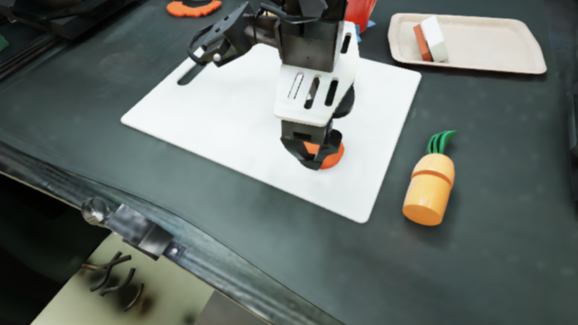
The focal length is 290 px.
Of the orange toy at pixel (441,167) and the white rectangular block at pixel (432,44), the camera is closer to the orange toy.
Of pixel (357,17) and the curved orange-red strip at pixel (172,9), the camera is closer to pixel (357,17).
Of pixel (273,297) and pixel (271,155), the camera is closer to pixel (273,297).
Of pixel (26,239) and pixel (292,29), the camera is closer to pixel (292,29).
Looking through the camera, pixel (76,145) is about 15.1 inches away.
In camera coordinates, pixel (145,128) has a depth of 15.5 inches.
